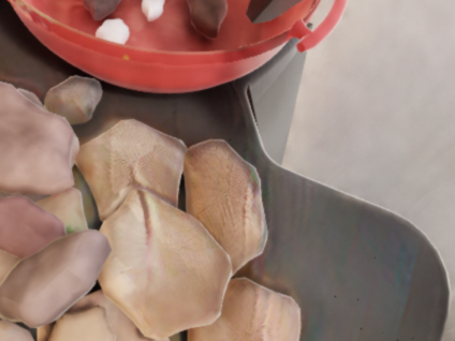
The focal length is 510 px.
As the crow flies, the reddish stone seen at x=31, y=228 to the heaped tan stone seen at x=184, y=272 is 2 in.
